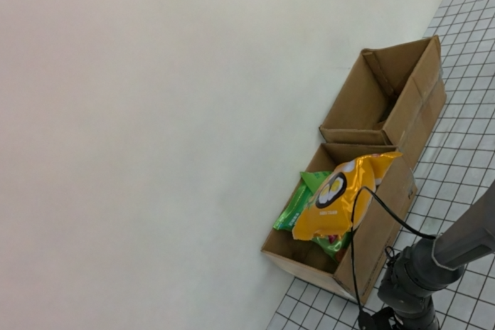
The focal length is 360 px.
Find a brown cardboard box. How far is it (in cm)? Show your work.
Pixel: (402, 86)
Endpoints: (349, 73), (439, 115)
Size in the image = √((439 - 349)² + (115 - 73)²) = 99 px
Actual size ≈ 25.0 cm
Depth = focal length · actual size / size in the image = 360 · 25.0 / 99 = 90.9 cm
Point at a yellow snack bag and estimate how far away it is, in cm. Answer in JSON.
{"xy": [338, 209], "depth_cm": 62.3}
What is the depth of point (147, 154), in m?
0.582
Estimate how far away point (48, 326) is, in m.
0.522
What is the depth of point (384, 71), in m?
0.962
